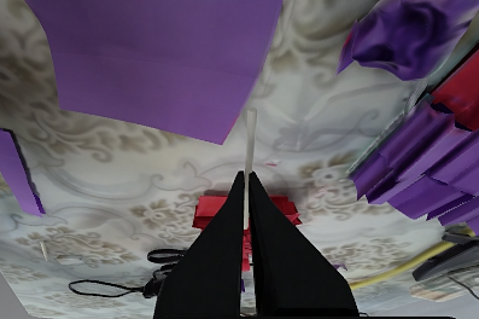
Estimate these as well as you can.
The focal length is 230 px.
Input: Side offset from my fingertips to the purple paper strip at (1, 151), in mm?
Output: Lining my fingers up with the purple paper strip at (1, 151) takes a sideways move of 233 millimetres to the left.
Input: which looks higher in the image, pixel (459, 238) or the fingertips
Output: In the image, the fingertips appear higher than pixel (459, 238).
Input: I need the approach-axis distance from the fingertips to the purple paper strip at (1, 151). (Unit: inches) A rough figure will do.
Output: Counting only the direction the gripper points, the purple paper strip at (1, 151) is ahead of the jaw tips by 3 inches.
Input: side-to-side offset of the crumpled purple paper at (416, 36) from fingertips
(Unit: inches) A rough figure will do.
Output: To line the gripper up with the crumpled purple paper at (416, 36), it needs to move 4 inches to the right.
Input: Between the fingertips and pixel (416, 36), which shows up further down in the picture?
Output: In the picture, the fingertips appear further down.
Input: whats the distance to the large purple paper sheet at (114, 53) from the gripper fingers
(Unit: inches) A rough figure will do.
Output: The Euclidean distance from the gripper fingertips to the large purple paper sheet at (114, 53) is 5 inches.
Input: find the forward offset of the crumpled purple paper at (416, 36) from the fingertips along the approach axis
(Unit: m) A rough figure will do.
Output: The remaining forward travel before the fingers are even with the crumpled purple paper at (416, 36) is 0.04 metres.
